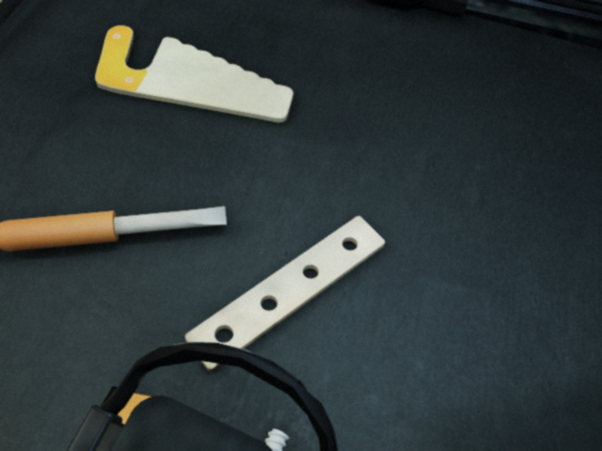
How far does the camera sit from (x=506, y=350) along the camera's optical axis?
399mm

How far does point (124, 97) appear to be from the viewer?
506mm

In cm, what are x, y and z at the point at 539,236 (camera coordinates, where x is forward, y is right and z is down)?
(44.9, 17.4, 0.8)

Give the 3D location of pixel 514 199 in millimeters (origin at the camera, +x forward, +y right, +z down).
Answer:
(467, 162, -20)

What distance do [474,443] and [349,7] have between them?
404 millimetres

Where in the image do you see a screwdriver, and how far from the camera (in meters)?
[53,231], 0.409 meters

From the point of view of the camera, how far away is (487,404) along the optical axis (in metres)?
0.379

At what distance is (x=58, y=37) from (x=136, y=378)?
44.6 centimetres

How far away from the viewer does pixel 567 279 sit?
43.0 centimetres

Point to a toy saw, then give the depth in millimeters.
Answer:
[208, 76], 515 millimeters

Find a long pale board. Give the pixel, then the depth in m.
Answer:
(300, 290), 0.409 m

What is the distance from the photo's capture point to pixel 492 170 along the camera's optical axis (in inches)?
18.96

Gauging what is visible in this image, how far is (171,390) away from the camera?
37.4cm

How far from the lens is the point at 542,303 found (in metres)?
0.419

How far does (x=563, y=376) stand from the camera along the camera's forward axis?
391 millimetres

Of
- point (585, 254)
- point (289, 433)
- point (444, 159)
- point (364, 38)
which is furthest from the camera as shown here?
point (364, 38)

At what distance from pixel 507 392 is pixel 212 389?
18.3cm

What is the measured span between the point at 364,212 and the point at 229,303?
12.1 cm

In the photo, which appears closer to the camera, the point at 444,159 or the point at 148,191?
the point at 148,191

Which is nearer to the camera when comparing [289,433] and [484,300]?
[289,433]
